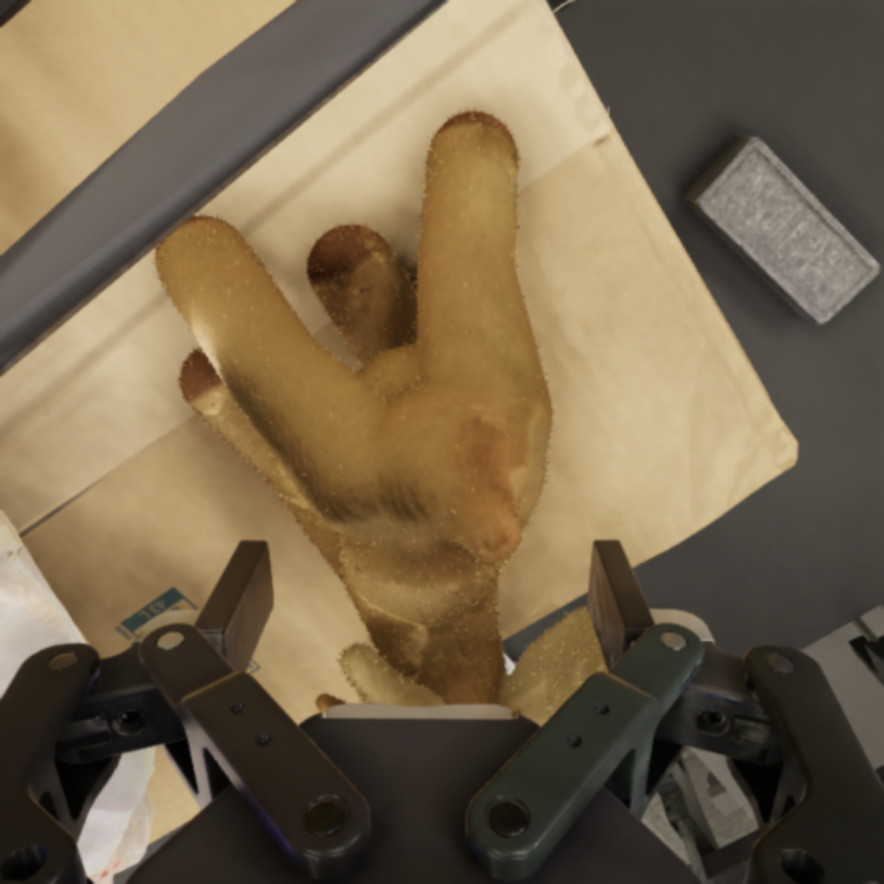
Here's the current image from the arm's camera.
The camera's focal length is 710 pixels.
gripper to the grey block: go left or go right?
=> right
Relative to the TCP, is the spot at (707, 426) off to the right?
=> yes
Sideways move to line up with the spot at (79, 420), please. Measure in centimeters.
=> 12.0 centimeters left
Current distance from fingertips to the spot at (209, 264) in centimeters?
=> 9.6 centimeters
